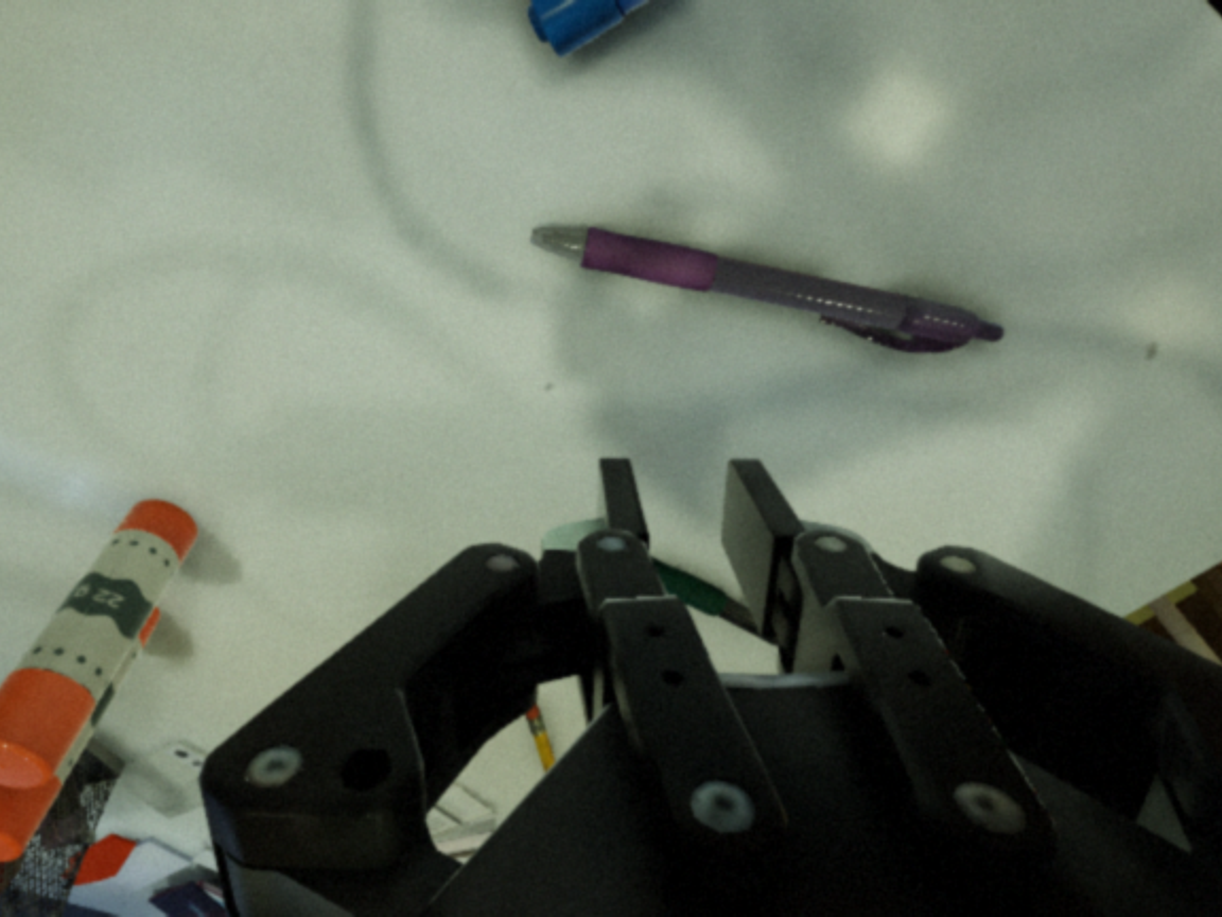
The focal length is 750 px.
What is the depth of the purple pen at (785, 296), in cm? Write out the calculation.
Actual size ≈ 14.0 cm
Opposite edges: (530, 242), (992, 341)
Size in pixels = √((992 - 530)² + (341 - 242)²) = 472 px
Depth = focal length · actual size / size in pixels = 750 · 14.0 / 472 = 22.2 cm
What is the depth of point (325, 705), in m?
0.088
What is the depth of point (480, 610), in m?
0.108
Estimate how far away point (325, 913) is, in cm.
7.6
